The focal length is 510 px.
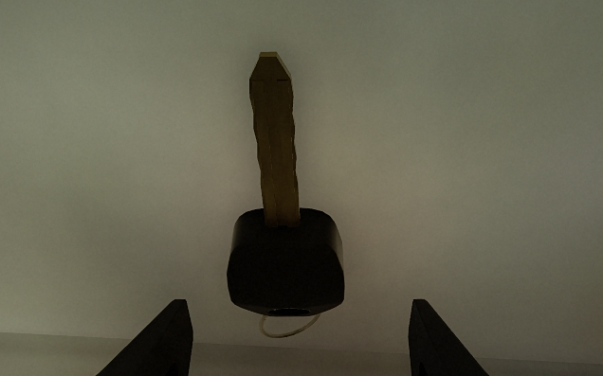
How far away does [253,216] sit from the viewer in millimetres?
122

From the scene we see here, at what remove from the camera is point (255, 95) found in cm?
9.2

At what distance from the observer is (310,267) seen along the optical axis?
122 mm

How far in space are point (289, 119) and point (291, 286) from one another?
50 millimetres

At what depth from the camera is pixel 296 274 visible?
0.12 meters

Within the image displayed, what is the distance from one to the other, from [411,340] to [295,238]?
41 millimetres

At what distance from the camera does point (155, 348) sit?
104 mm

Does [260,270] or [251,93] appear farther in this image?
[260,270]

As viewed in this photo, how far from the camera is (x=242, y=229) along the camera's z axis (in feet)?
0.40

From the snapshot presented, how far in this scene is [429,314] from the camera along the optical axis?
0.12 m

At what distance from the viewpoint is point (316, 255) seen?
118mm

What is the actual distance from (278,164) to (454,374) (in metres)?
0.05

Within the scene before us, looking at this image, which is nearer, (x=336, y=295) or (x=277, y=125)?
(x=277, y=125)

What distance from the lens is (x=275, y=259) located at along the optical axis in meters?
0.12

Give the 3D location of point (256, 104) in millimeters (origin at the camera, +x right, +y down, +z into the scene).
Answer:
(-8, -15, 94)

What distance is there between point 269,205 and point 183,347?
0.139ft

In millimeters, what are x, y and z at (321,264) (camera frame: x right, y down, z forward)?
(5, 18, 121)

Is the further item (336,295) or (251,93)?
(336,295)

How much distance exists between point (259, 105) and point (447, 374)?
61mm

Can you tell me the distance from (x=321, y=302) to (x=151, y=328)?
0.04 metres

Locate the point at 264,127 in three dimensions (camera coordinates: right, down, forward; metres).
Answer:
(-0.007, -0.012, 0.097)
